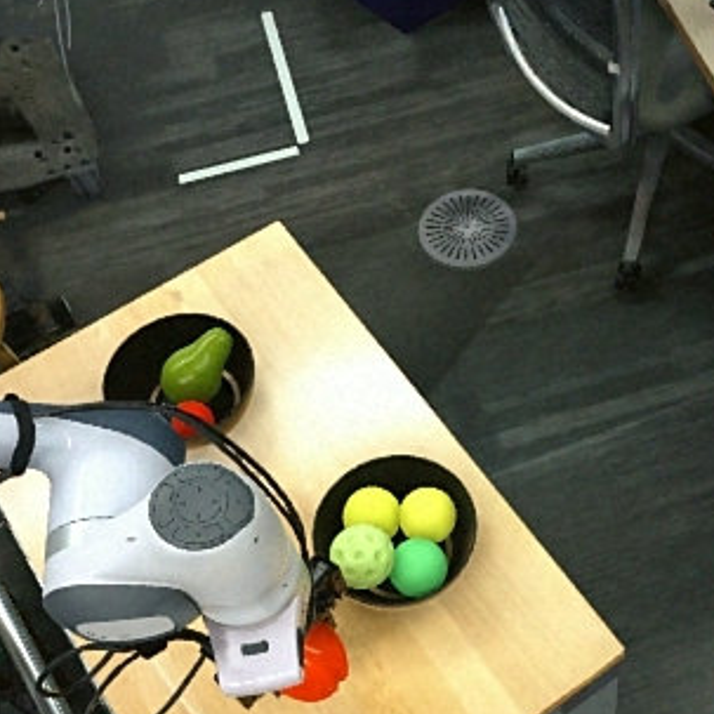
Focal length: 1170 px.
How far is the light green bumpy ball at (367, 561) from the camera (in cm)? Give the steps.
Physical size: about 6.4 cm
Opposite edges: (346, 528), (380, 581)
Size in the image = sqrt((380 - 346)^2 + (581 - 528)^2) = 63 px
Distance = focal length * physical size / size in the image = 1170 * 6.4 / 63 = 118.9 cm
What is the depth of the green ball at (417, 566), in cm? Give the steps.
Physical size: about 6.1 cm
Opposite edges: (391, 580), (445, 553)
Size in the image = sqrt((445 - 391)^2 + (580 - 553)^2) = 60 px
Distance = focal length * physical size / size in the image = 1170 * 6.1 / 60 = 119.0 cm
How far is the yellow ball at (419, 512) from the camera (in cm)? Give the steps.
Physical size: about 5.7 cm
Opposite edges: (400, 509), (454, 519)
Size in the image = sqrt((454 - 400)^2 + (519 - 509)^2) = 55 px
Distance = focal length * physical size / size in the image = 1170 * 5.7 / 55 = 121.3 cm
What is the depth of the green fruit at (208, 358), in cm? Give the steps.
Physical size: about 9.6 cm
Opposite edges: (169, 398), (230, 337)
Size in the image = sqrt((230 - 169)^2 + (398 - 337)^2) = 86 px
Distance = focal length * physical size / size in the image = 1170 * 9.6 / 86 = 130.6 cm
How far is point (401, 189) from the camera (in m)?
2.663
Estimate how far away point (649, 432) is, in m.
2.315
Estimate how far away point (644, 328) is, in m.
2.441
